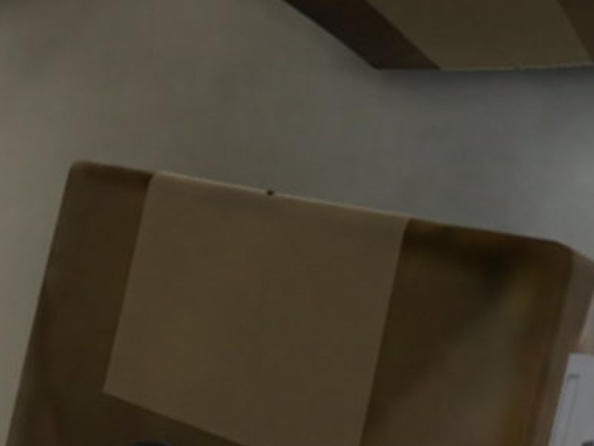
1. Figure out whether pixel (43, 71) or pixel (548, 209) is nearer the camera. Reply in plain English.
The closer one is pixel (548, 209).
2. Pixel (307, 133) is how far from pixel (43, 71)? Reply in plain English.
~5.4 inches
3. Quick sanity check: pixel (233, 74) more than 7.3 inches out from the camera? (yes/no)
yes
